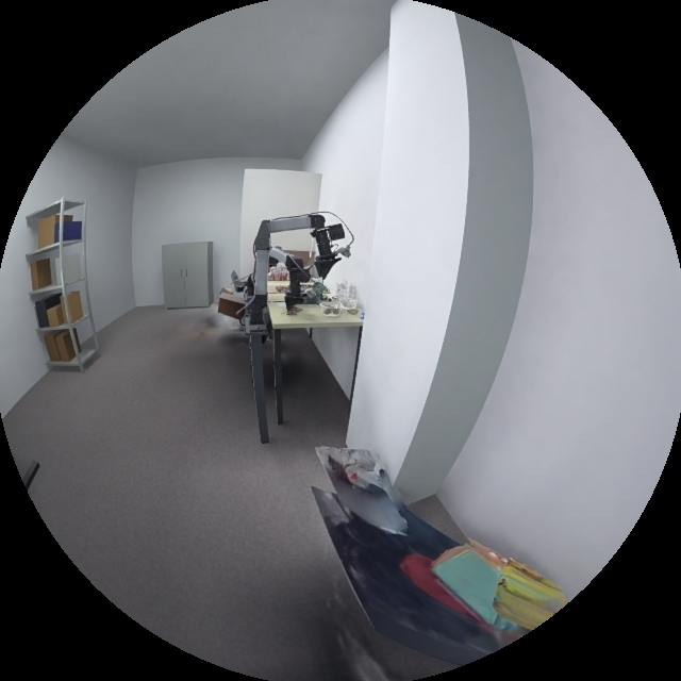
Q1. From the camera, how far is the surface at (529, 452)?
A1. 59.0 cm.

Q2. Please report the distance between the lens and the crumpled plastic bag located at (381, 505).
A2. 75.3 cm.

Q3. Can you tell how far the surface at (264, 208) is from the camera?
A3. 233.5 cm.

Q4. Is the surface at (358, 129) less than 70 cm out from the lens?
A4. No.

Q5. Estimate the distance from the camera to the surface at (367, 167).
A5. 134.2 cm.

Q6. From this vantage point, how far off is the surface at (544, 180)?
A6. 45.9 cm.

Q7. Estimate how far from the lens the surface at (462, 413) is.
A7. 78.8 cm.

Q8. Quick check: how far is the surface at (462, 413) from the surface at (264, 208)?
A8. 269.4 cm.

